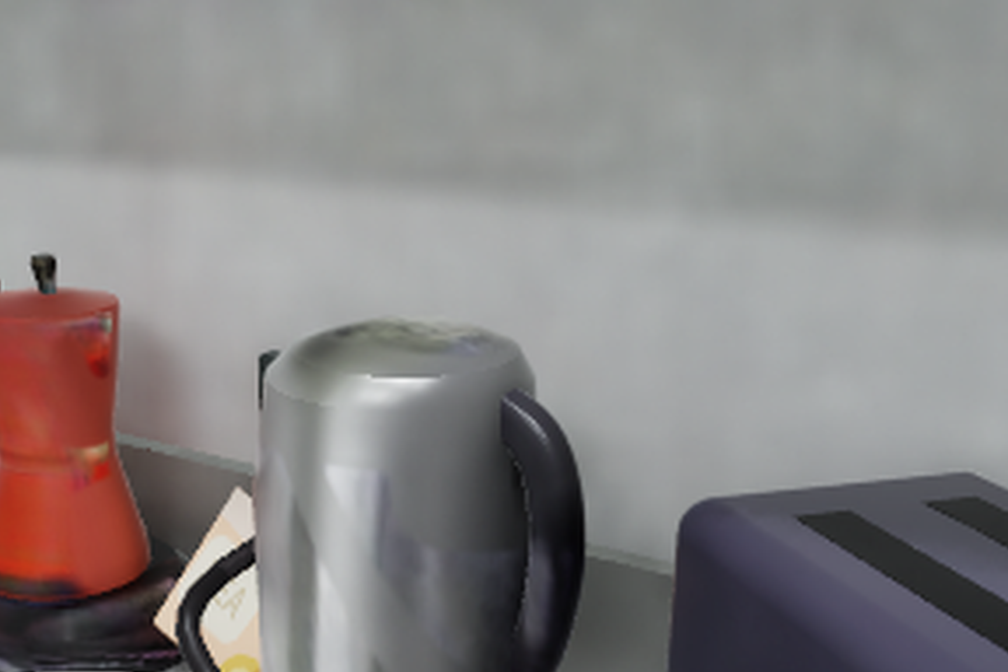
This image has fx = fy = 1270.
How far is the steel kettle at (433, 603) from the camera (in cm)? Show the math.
Actual span ≈ 14.0 cm
Edge pixels: (259, 603), (580, 603)
Span in pixels = 580 - 259 = 321 px
Depth = focal length · actual span / span in pixels = 1270 · 14.0 / 321 = 55.4 cm
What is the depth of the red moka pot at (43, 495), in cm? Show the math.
Actual span ≈ 19.7 cm
Edge pixels: (30, 287), (67, 597)
Span in pixels = √((67 - 30)² + (597 - 287)²) = 312 px
Depth = focal length · actual span / span in pixels = 1270 · 19.7 / 312 = 80.2 cm
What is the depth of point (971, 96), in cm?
58.8
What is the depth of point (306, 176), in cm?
80.4
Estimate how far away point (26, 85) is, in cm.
92.2
